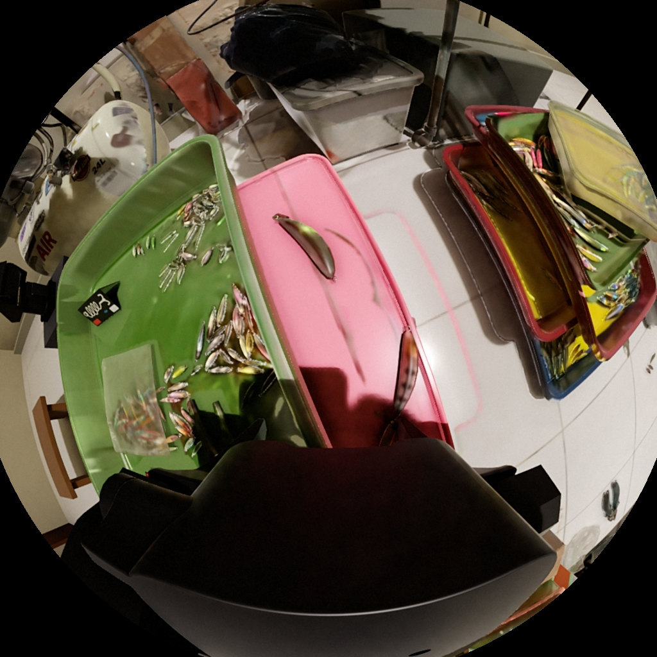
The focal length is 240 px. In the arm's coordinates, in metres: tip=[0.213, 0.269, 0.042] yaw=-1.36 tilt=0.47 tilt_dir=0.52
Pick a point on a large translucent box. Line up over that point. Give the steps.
Large translucent box: at (352, 131)
Going straight down, the gripper lands at: (334, 422)
Offset right in the image ≈ 0.016 m
Offset up in the image ≈ 0.387 m
Image right, in the arm's axes = (cos(yaw), sin(yaw)) = (cos(-1.36), sin(-1.36)) = (0.209, -0.978)
Image up, in the arm's axes = (-sin(yaw), cos(yaw)) = (0.978, 0.209)
Move = offset right × image right + offset up × image up = 0.016 × (0.209, -0.978) + 0.387 × (0.978, 0.209) = (0.382, 0.065) m
Goal = tip + move = (0.213, 0.269) + (0.382, 0.065) = (0.595, 0.334) m
Length of the move = √(0.382² + 0.065²) = 0.387 m
Already lined up (within 0.02 m)? 0.387 ≥ 0.02, so no
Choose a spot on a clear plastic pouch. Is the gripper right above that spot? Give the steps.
Clear plastic pouch: at (127, 371)
Going straight down, the gripper lands at: (334, 422)
Offset right in the image ≈ -0.192 m
Offset up in the image ≈ 0.023 m
Image right, in the arm's axes = (cos(yaw), sin(yaw)) = (cos(-1.36), sin(-1.36)) = (0.209, -0.978)
Image up, in the arm's axes = (-sin(yaw), cos(yaw)) = (0.978, 0.209)
Move = offset right × image right + offset up × image up = -0.192 × (0.209, -0.978) + 0.023 × (0.978, 0.209) = (-0.018, 0.193) m
Goal = tip + move = (0.213, 0.269) + (-0.018, 0.193) = (0.195, 0.462) m
Length of the move = √((-0.018)² + 0.193²) = 0.194 m
Lined up (within 0.02 m)? 0.194 ≥ 0.02, so no
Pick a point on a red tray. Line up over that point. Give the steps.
Red tray: at (596, 326)
Going straight down, the gripper lands at: (334, 422)
Offset right in the image ≈ 0.382 m
Offset up in the image ≈ 0.072 m
Image right, in the arm's axes = (cos(yaw), sin(yaw)) = (cos(-1.36), sin(-1.36)) = (0.209, -0.978)
Image up, in the arm's axes = (-sin(yaw), cos(yaw)) = (0.978, 0.209)
Move = offset right × image right + offset up × image up = 0.382 × (0.209, -0.978) + 0.072 × (0.978, 0.209) = (0.150, -0.359) m
Goal = tip + move = (0.213, 0.269) + (0.150, -0.359) = (0.363, -0.090) m
Length of the move = √(0.150² + (-0.359)²) = 0.389 m
Already lined up (within 0.02 m)? 0.389 ≥ 0.02, so no
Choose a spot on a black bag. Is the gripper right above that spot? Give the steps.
Black bag: at (285, 63)
Going straight down, the gripper lands at: (334, 422)
Offset right in the image ≈ -0.060 m
Offset up in the image ≈ 0.417 m
Image right, in the arm's axes = (cos(yaw), sin(yaw)) = (cos(-1.36), sin(-1.36)) = (0.209, -0.978)
Image up, in the arm's axes = (-sin(yaw), cos(yaw)) = (0.978, 0.209)
Move = offset right × image right + offset up × image up = -0.060 × (0.209, -0.978) + 0.417 × (0.978, 0.209) = (0.395, 0.146) m
Goal = tip + move = (0.213, 0.269) + (0.395, 0.146) = (0.608, 0.415) m
Length of the move = √(0.395² + 0.146²) = 0.421 m
Lined up (within 0.02 m)? 0.421 ≥ 0.02, so no
